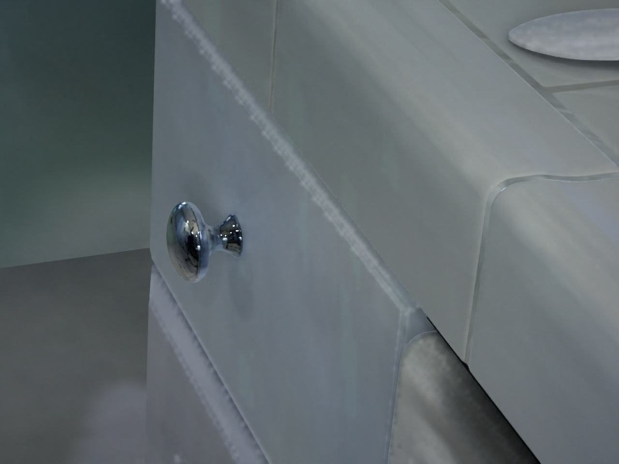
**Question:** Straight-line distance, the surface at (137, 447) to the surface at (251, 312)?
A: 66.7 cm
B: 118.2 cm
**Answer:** B

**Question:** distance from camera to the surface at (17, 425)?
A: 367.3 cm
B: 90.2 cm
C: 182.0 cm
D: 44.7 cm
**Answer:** C

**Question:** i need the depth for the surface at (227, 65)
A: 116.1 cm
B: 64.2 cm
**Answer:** B

